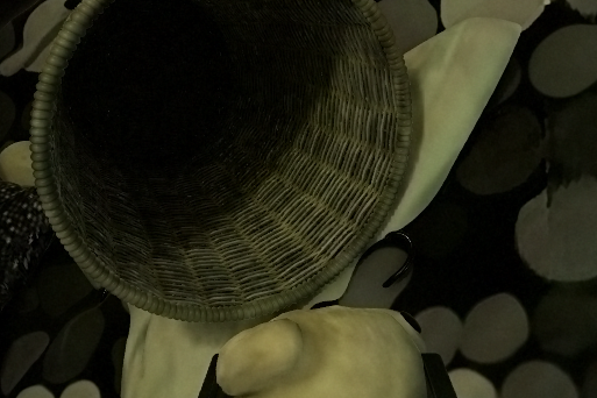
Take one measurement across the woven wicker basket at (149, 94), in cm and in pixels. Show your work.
Real span: about 27.3 cm
Edges: (66, 251), (376, 2)
Span in pixels = sqrt((376 - 66)^2 + (251 - 2)^2) = 398 px
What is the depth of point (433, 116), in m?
0.541
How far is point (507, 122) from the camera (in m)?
0.534
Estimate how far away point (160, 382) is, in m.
0.554
